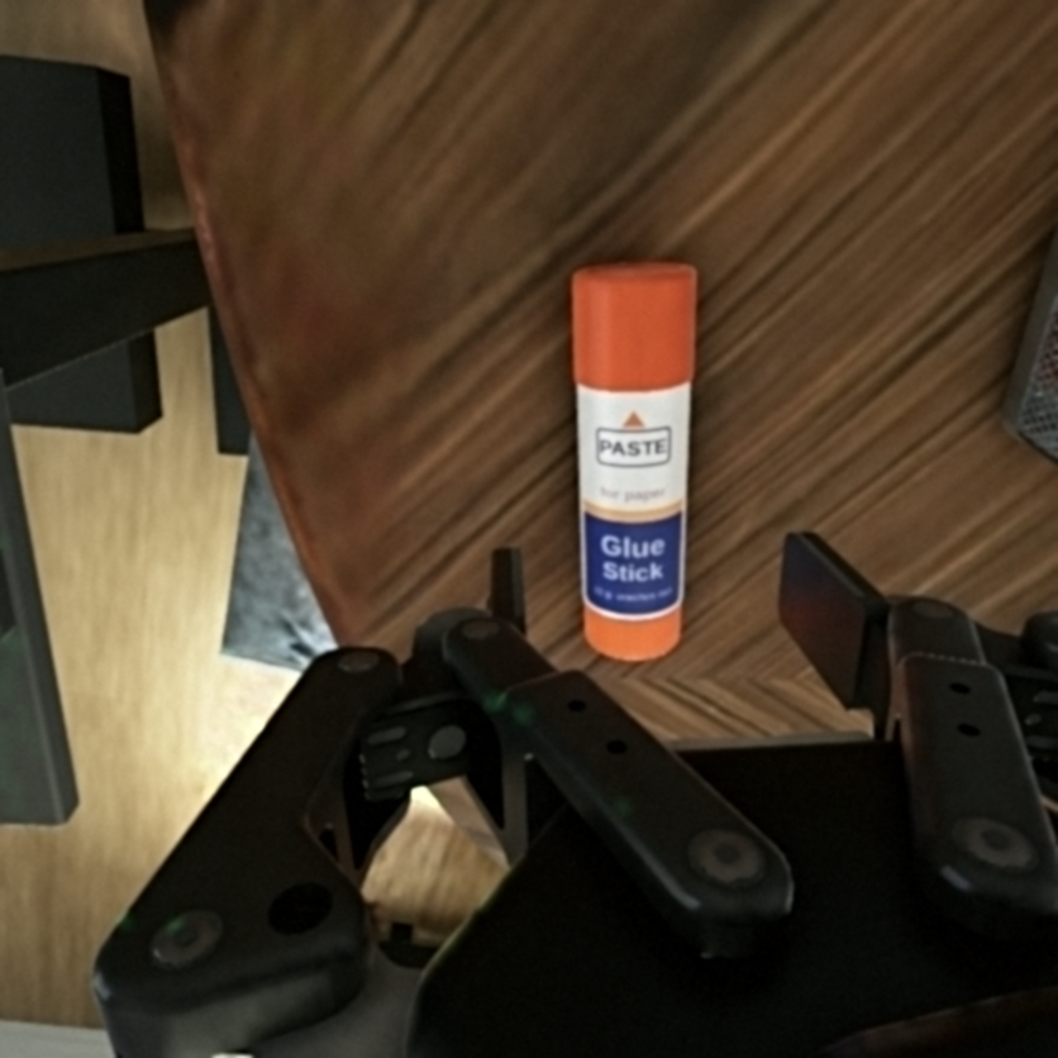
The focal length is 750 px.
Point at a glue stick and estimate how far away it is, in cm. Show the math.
Pixel: (625, 488)
Endpoints: (582, 521), (684, 520)
Apparent size = sqrt((684 - 582)^2 + (521 - 520)^2) = 102 px
Physical size: about 2.5 cm
Depth = focal length * physical size / apparent size = 750 * 2.5 / 102 = 18.4 cm
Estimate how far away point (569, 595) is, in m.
0.220
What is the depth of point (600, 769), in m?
0.081
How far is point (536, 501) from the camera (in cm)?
20.7
